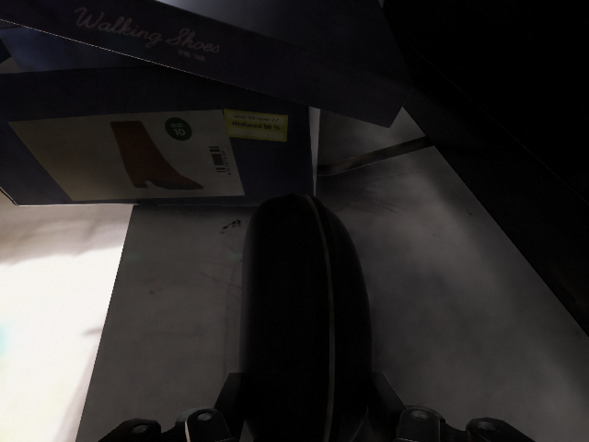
From where this photo was taken, how far away is the surface at (x=121, y=189) in cm? Format: JSON
Answer:
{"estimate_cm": 27.7}
Distance of the surface at (x=412, y=335) from the lens in cm? Format: JSON
Answer:
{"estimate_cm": 21.1}
Tell me the distance between the camera and the surface at (x=300, y=125). Answer in cm. Format: JSON
Answer:
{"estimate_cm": 22.2}
What's the as-the-crow-flies distance from the surface at (x=196, y=278) to the surface at (x=428, y=326) in cm? Format: JSON
Answer:
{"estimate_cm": 15.8}
Can you measure the surface at (x=383, y=284) to the surface at (x=300, y=125) in cm? Format: JSON
Answer:
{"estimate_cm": 12.1}
How far from the camera would you say the surface at (x=428, y=326) is in cm? Format: JSON
Answer:
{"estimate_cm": 21.5}
Looking at this photo, what's the depth of the surface at (x=383, y=284) in cm? Format: JSON
Answer:
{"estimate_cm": 23.7}
How distant is the surface at (x=299, y=120) from the surface at (x=121, y=189) in cm? Format: JSON
Answer:
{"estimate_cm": 16.0}
